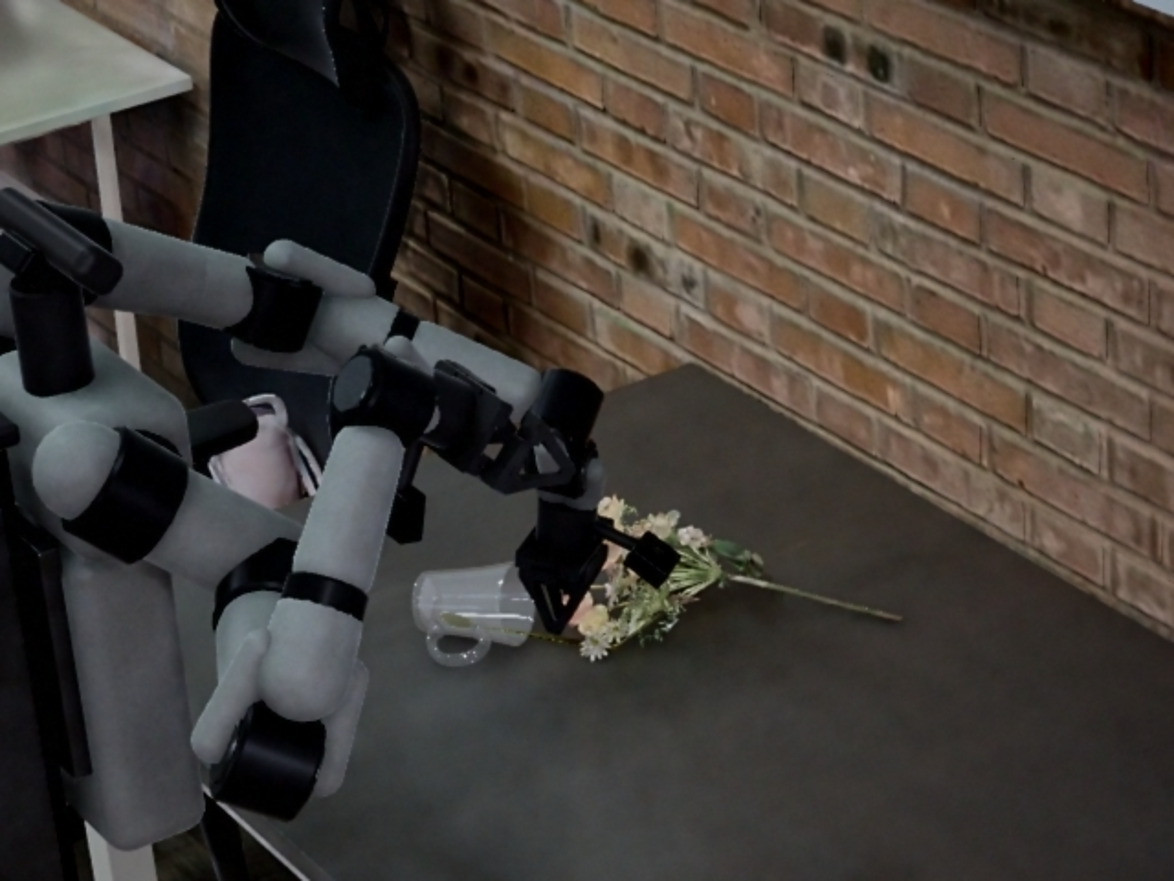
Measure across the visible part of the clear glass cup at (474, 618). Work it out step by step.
Actual size ~ 8.9 cm
Edges: (469, 569), (479, 658)
Size in pixels = sqrt((479 - 469)**2 + (658 - 569)**2) = 90 px
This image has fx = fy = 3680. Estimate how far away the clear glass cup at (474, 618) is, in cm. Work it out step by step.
Depth = focal length * actual size / size in pixels = 3680 * 8.9 / 90 = 363.9 cm
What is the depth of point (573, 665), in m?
3.468
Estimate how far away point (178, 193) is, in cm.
513.2
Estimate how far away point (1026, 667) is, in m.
3.401
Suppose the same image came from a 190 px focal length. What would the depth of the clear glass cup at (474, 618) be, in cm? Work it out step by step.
Depth = focal length * actual size / size in pixels = 190 * 8.9 / 90 = 18.8 cm
